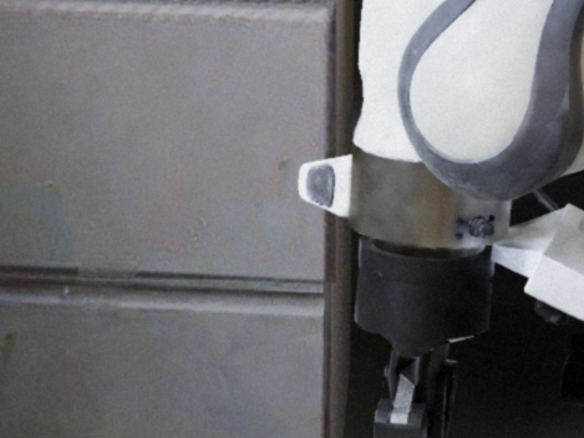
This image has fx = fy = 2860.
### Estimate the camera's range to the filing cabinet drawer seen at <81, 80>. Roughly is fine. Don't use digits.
Two hundred sixty-eight centimetres.

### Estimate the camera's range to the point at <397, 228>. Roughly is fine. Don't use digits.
One hundred fifty-three centimetres.

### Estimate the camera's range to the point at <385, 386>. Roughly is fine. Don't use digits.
One hundred fifty-seven centimetres.

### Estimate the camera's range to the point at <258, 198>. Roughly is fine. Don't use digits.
Two hundred seventy-two centimetres.

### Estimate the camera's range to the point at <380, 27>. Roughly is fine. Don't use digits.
One hundred fifty-two centimetres.

